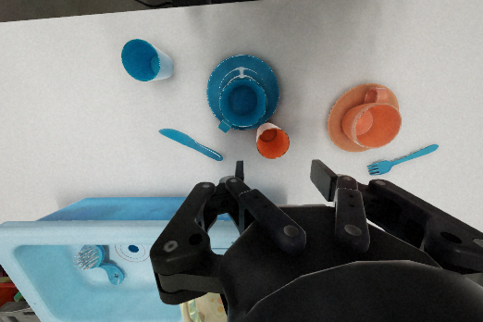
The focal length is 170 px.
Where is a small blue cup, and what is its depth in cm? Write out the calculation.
Position in the image: (138, 56)
Edges: (135, 79), (156, 47)
Apparent size = √((156 − 135)² + (79 − 47)²) = 38 px
Actual size ≈ 4.2 cm
Depth = focal length × actual size ÷ apparent size = 170 × 4.2 ÷ 38 = 18.8 cm
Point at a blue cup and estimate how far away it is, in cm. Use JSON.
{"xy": [242, 95], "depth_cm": 23.9}
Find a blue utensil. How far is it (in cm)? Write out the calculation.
Position in the image: (93, 256)
Edges: (78, 252), (123, 272)
Apparent size = √((123 − 78)² + (272 − 252)²) = 49 px
Actual size ≈ 8.1 cm
Depth = focal length × actual size ÷ apparent size = 170 × 8.1 ÷ 49 = 28.1 cm
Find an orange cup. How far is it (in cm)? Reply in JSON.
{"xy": [271, 142], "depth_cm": 26.1}
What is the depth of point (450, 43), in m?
0.222
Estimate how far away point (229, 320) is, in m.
0.050
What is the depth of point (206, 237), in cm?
7.4
